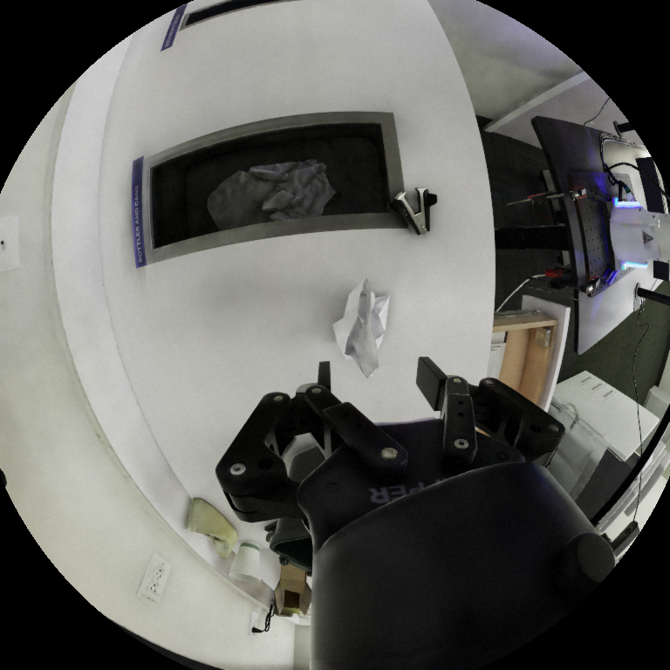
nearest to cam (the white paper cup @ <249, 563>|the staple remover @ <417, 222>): the staple remover
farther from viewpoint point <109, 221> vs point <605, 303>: point <605, 303>
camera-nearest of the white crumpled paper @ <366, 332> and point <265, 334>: the white crumpled paper @ <366, 332>
